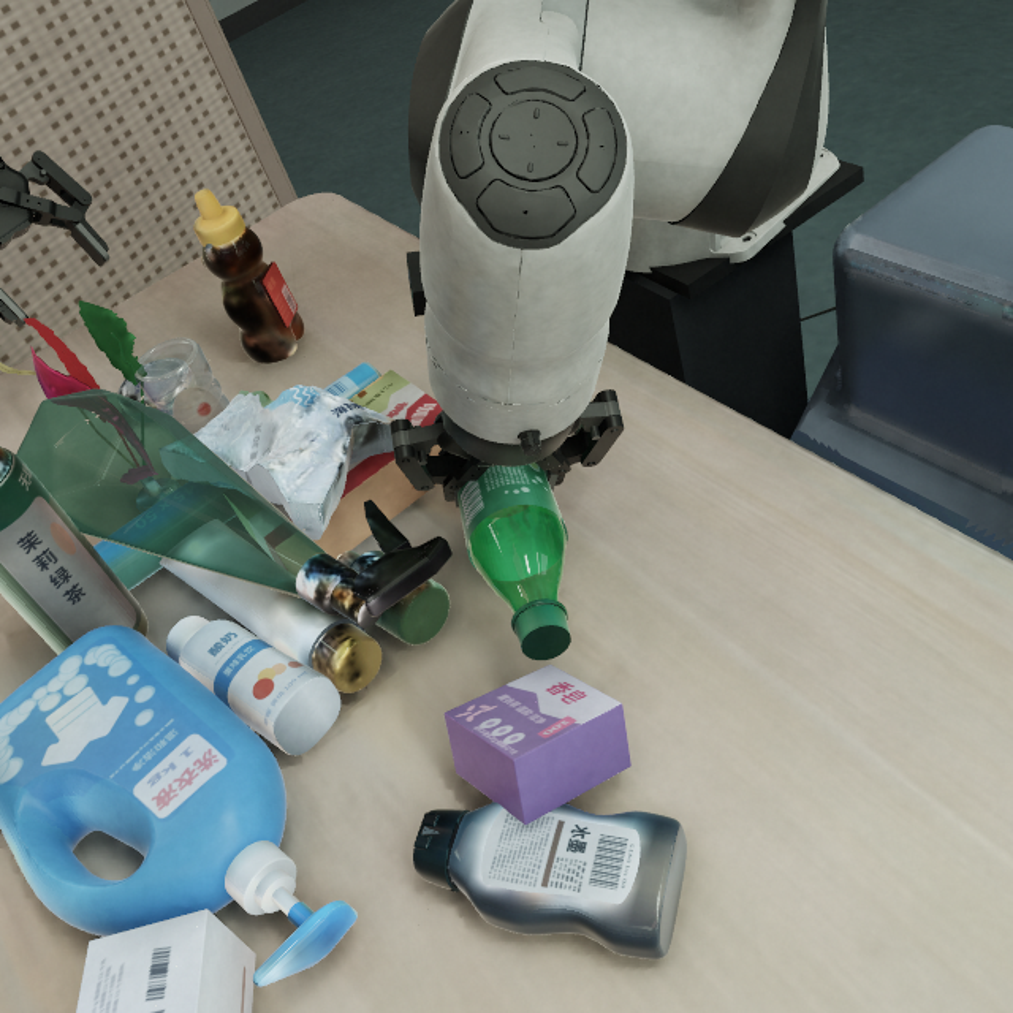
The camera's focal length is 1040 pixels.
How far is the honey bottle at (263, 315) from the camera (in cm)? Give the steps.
Physical size ≈ 11.7 cm
Edges: (229, 242), (285, 359)
Size in the image = √((285 - 229)² + (359 - 242)²) = 130 px
Depth = focal length × physical size / size in the image = 1040 × 11.7 / 130 = 93.6 cm
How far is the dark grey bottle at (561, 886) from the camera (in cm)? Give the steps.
Physical size ≈ 5.9 cm
Edges: (553, 933), (576, 809)
Size in the image = √((576 - 553)² + (933 - 809)²) = 126 px
Depth = focal length × physical size / size in the image = 1040 × 5.9 / 126 = 48.7 cm
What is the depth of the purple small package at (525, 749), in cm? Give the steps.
Physical size ≈ 9.5 cm
Edges: (463, 778), (621, 705)
Size in the image = √((621 - 463)² + (778 - 705)²) = 174 px
Depth = focal length × physical size / size in the image = 1040 × 9.5 / 174 = 56.8 cm
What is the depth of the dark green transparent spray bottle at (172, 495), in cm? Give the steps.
Physical size ≈ 8.4 cm
Edges: (137, 550), (205, 446)
Size in the image = √((205 - 137)² + (550 - 446)²) = 124 px
Depth = focal length × physical size / size in the image = 1040 × 8.4 / 124 = 70.5 cm
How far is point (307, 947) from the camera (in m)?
0.51
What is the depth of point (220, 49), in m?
1.45
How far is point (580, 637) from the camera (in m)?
0.64
